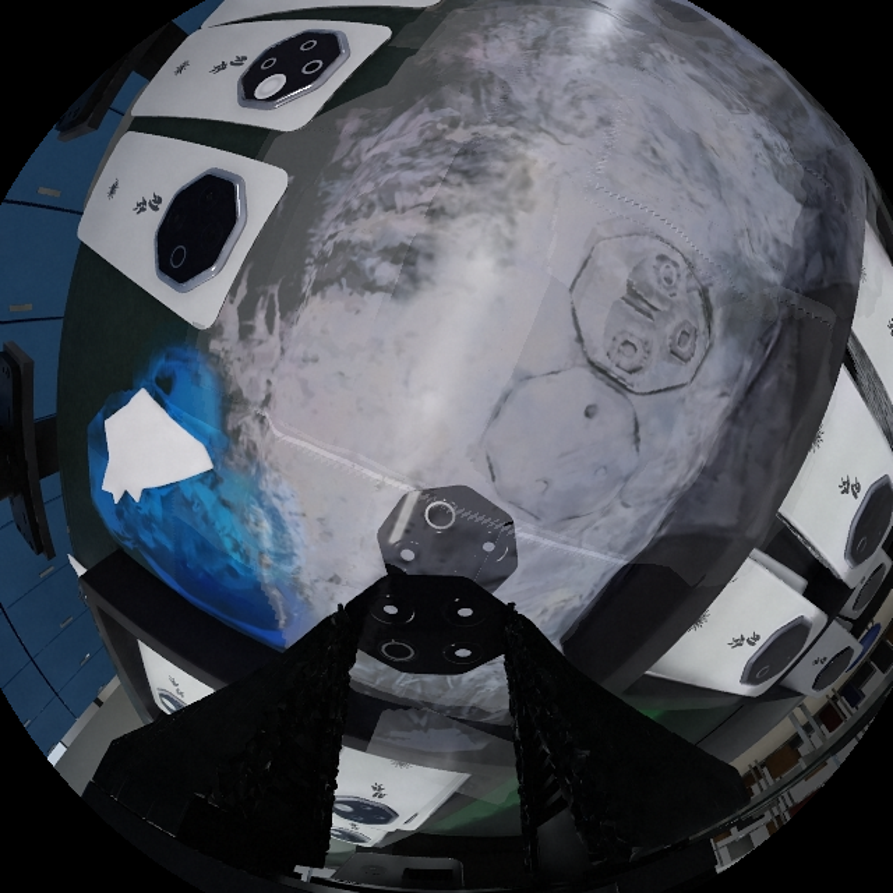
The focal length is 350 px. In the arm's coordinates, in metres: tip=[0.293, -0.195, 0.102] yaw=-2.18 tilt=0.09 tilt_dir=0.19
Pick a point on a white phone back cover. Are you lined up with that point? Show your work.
White phone back cover: at (290, 105)
Going straight down, the gripper lands at: (437, 570)
Gap right in the picture ≈ -0.065 m
Gap up in the picture ≈ 0.193 m
Picture right, in the arm's axes = (cos(yaw), sin(yaw)) = (cos(-2.18), sin(-2.18)) = (-0.572, -0.820)
Picture up, in the arm's axes = (-sin(yaw), cos(yaw)) = (0.820, -0.572)
Move = gap right * picture right + gap up * picture up = -0.065 * (-0.572, -0.820) + 0.193 * (0.820, -0.572) = (0.195, -0.057) m
Goal = tip + move = (0.293, -0.195) + (0.195, -0.057) = (0.488, -0.252) m
Length of the move = sqrt(0.195^2 + (-0.057)^2) = 0.203 m
Lined up (within 0.02 m)? 0.203 >= 0.02, so no
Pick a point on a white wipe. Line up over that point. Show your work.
White wipe: at (149, 429)
Going straight down, the gripper lands at: (437, 570)
Gap right in the picture ≈ -0.140 m
Gap up in the picture ≈ 0.050 m
Picture right, in the arm's axes = (cos(yaw), sin(yaw)) = (cos(-2.18), sin(-2.18)) = (-0.572, -0.820)
Picture up, in the arm's axes = (-sin(yaw), cos(yaw)) = (0.820, -0.572)
Move = gap right * picture right + gap up * picture up = -0.140 * (-0.572, -0.820) + 0.050 * (0.820, -0.572) = (0.121, 0.086) m
Goal = tip + move = (0.293, -0.195) + (0.121, 0.086) = (0.414, -0.109) m
Length of the move = sqrt(0.121^2 + 0.086^2) = 0.148 m
Lined up to begin with (within 0.02 m)? 0.148 >= 0.02, so no
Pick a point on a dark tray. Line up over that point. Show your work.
Dark tray: at (144, 618)
Going straight down, the gripper lands at: (437, 570)
Gap right in the picture ≈ -0.169 m
Gap up in the picture ≈ -0.053 m
Picture right, in the arm's axes = (cos(yaw), sin(yaw)) = (cos(-2.18), sin(-2.18)) = (-0.572, -0.820)
Picture up, in the arm's axes = (-sin(yaw), cos(yaw)) = (0.820, -0.572)
Move = gap right * picture right + gap up * picture up = -0.169 * (-0.572, -0.820) + (-0.053) * (0.820, -0.572) = (0.053, 0.169) m
Goal = tip + move = (0.293, -0.195) + (0.053, 0.169) = (0.346, -0.026) m
Length of the move = sqrt(0.053^2 + 0.169^2) = 0.177 m
Lined up to begin with (within 0.02 m)? 0.177 >= 0.02, so no
